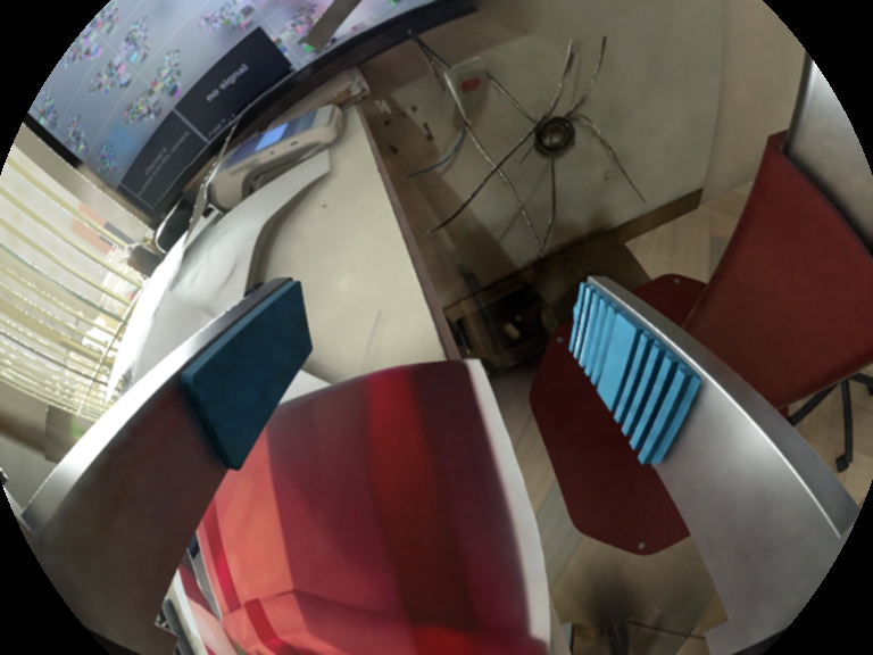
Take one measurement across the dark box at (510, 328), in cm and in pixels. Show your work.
True span ~ 26.5 cm
Endpoints: (467, 351), (550, 308)
Apparent span = sqrt((550 - 467)**2 + (351 - 308)**2) = 93 px
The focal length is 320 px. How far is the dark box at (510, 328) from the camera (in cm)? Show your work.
Depth = focal length * true span / apparent span = 320 * 26.5 / 93 = 91.2 cm
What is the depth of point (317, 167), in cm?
26.8
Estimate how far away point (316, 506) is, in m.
0.11
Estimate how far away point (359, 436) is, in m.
0.11
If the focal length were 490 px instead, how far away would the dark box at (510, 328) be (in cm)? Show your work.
Depth = focal length * true span / apparent span = 490 * 26.5 / 93 = 139.6 cm
